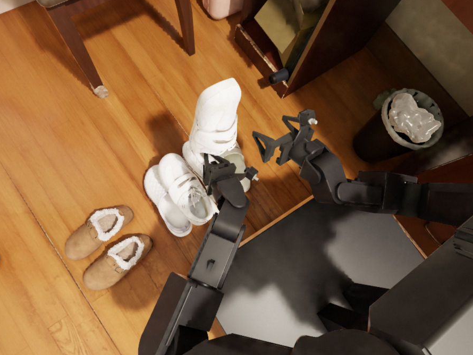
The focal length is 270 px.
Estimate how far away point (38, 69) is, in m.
1.027
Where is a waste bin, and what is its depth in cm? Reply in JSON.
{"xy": [407, 125], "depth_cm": 88.2}
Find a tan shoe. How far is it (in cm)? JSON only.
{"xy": [119, 217], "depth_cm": 85.5}
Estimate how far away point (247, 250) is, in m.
0.738
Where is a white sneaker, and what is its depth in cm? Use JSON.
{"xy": [205, 136], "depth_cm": 57.7}
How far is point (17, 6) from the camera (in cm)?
107.0
